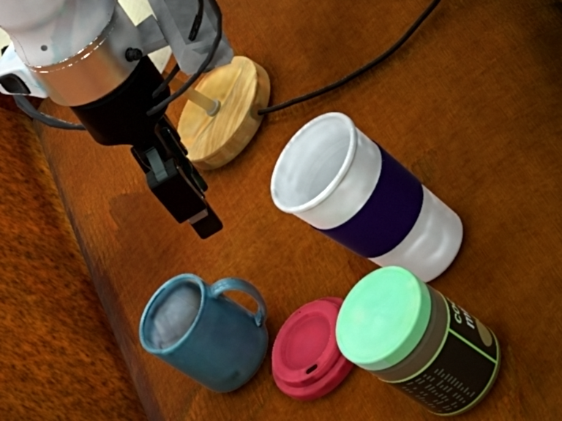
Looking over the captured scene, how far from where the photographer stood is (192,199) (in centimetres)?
160.9

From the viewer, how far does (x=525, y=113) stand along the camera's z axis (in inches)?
68.47

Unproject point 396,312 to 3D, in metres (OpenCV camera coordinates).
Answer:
(0.089, 0.078, 1.535)

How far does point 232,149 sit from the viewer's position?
1970 millimetres

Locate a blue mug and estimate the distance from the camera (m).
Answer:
(210, 330), 1.739 m

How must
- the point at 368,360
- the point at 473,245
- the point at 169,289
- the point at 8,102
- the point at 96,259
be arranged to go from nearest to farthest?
1. the point at 368,360
2. the point at 473,245
3. the point at 169,289
4. the point at 96,259
5. the point at 8,102

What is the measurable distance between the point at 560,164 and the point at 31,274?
2.044ft

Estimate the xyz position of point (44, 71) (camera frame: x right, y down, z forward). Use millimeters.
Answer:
(-182, -107, 1543)

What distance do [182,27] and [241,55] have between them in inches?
20.12

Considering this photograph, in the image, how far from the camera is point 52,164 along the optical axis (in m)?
2.286

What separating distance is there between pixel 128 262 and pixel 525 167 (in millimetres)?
519

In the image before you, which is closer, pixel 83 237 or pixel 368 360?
pixel 368 360

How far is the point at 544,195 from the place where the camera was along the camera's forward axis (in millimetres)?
1658

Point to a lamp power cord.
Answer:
(404,36)

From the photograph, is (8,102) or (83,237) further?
(8,102)

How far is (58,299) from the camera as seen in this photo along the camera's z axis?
2036 millimetres

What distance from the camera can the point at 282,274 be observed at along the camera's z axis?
183.3 centimetres

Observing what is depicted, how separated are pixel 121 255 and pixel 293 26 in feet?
0.966

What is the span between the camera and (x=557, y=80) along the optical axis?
5.757 ft

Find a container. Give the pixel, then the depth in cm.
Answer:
[453, 383], 156.3 cm
